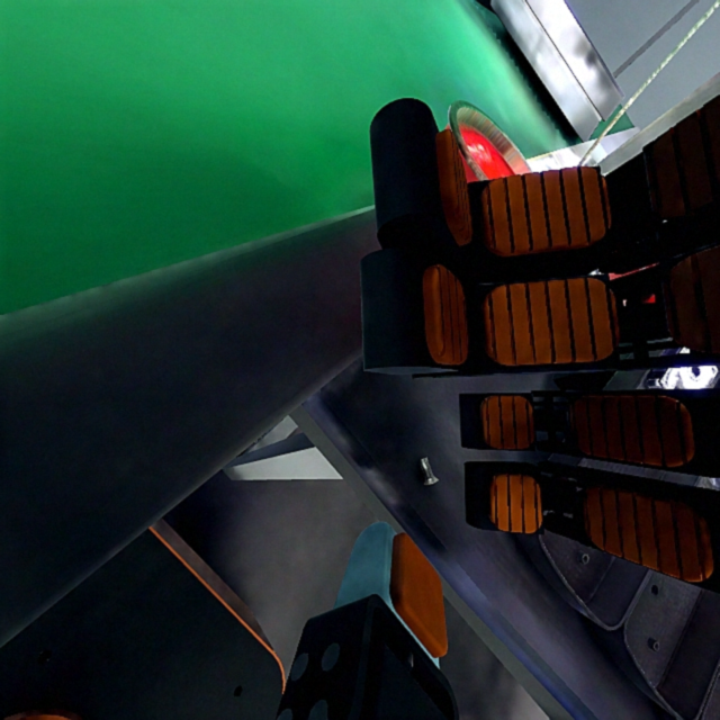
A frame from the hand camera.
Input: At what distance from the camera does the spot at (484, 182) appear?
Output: About 6.6 cm
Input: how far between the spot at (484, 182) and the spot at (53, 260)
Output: About 14.0 cm
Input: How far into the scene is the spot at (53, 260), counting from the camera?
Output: About 10.1 cm
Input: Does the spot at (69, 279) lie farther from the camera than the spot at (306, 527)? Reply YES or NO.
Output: NO
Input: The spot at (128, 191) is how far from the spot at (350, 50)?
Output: About 28.1 cm
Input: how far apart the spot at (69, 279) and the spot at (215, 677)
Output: About 61.2 cm
